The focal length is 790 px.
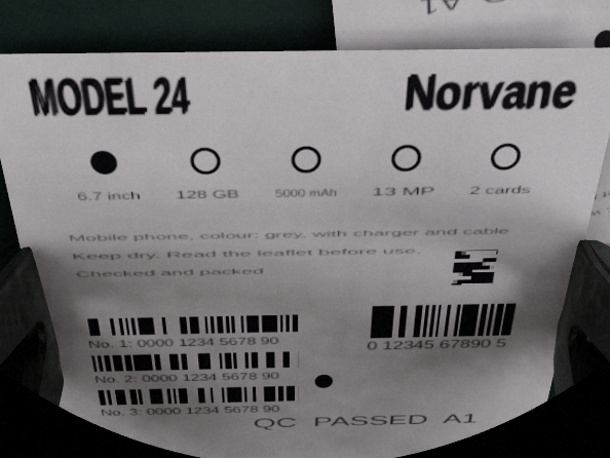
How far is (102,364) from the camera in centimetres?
11.8

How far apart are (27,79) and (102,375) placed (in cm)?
4.8

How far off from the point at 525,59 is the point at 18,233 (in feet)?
0.228

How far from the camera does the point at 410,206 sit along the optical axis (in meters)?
0.106

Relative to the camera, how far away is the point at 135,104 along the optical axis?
0.317ft

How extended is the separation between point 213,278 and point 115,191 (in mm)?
19

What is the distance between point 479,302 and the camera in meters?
0.115

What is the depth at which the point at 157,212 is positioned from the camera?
10.5 cm

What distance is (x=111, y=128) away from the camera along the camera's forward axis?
0.322ft

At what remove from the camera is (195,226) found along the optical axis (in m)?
0.106

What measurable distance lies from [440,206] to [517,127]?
0.014 metres

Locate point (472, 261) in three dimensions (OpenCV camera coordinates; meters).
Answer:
(0.024, 0.005, 0.111)

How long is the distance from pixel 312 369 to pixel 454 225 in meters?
0.032

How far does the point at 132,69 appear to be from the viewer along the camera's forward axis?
0.094 m

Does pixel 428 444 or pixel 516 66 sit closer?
pixel 516 66

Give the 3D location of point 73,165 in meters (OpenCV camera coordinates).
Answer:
(-0.030, -0.008, 0.101)

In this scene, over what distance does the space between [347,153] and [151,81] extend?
26mm

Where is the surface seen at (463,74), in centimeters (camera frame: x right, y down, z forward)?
(1.9, -1.9, 9.6)

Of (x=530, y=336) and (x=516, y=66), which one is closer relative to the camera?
(x=516, y=66)

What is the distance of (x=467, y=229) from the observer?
10.8 cm

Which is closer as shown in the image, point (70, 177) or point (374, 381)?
point (70, 177)
